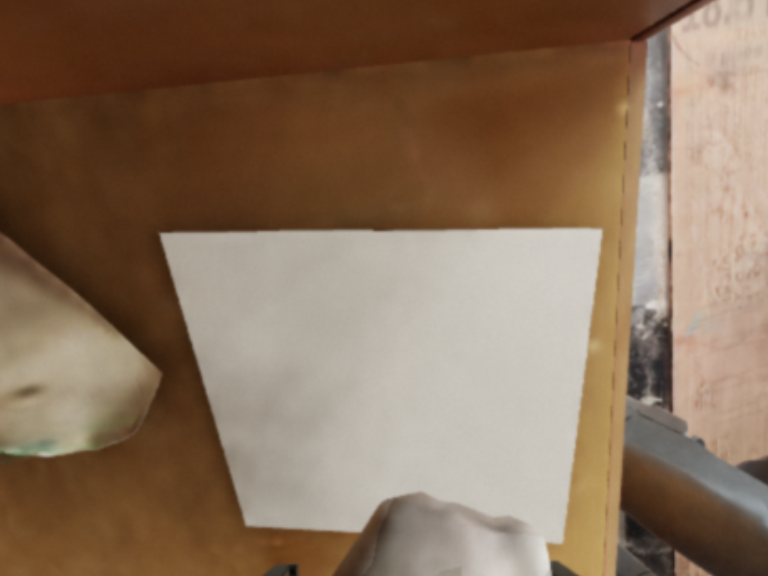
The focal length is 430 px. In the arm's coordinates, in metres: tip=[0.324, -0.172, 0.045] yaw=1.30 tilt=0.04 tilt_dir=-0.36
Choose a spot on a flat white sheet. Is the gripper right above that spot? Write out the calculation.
Flat white sheet: at (407, 322)
Spot straight below the gripper: (403, 394)
Gap right in the picture: about 0.000 m
Gap up in the picture: about 0.028 m
Picture right, in the arm's axes = (cos(yaw), sin(yaw)) = (cos(1.30), sin(1.30)) = (0.267, 0.964)
Picture up, in the arm's axes = (-sin(yaw), cos(yaw)) = (-0.964, 0.267)
Move = gap right * picture right + gap up * picture up = 0.000 * (0.267, 0.964) + 0.028 * (-0.964, 0.267) = (-0.027, 0.007) m
Target = tip + move = (0.324, -0.172) + (-0.027, 0.007) = (0.297, -0.165) m
Length of the move = sqrt((-0.027)^2 + 0.007^2) = 0.028 m
Lined up (within 0.02 m)? 0.028 >= 0.02, so no
